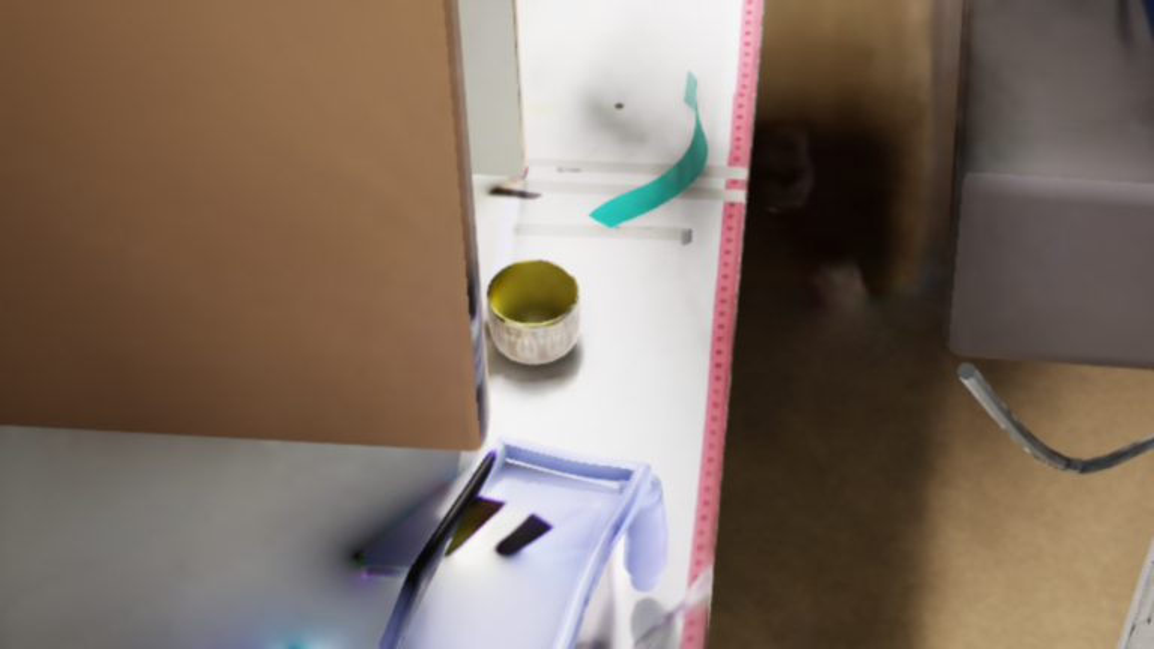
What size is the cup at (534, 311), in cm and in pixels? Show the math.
True span ≈ 6.1 cm
Endpoints: (534, 260), (534, 363)
Span in pixels = 363 − 260 = 103 px
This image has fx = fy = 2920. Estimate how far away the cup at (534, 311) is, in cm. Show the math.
Distance from the camera = focal length × true span / span in pixels = 2920 × 6.1 / 103 = 172.9 cm
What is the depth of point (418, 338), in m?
1.554
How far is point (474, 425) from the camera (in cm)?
160.1
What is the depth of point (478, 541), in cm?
147.1
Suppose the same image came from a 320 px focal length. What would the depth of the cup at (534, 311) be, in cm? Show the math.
Distance from the camera = focal length × true span / span in pixels = 320 × 6.1 / 103 = 19.0 cm
